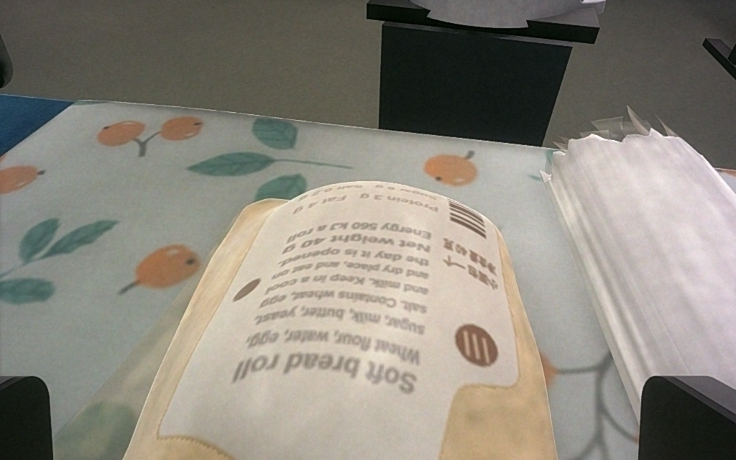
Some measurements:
* **more remote of pixel [675, 189] and pixel [663, 341]:** pixel [675, 189]
* **more remote of pixel [393, 126] and pixel [443, 453]:** pixel [393, 126]
* **more remote of pixel [562, 49] and pixel [661, 363]:** pixel [562, 49]
* **pixel [622, 152] depth from viewpoint:** 15.6 cm
* **point-to-point distance pixel [622, 152]–pixel [675, 189]:** 2.4 cm
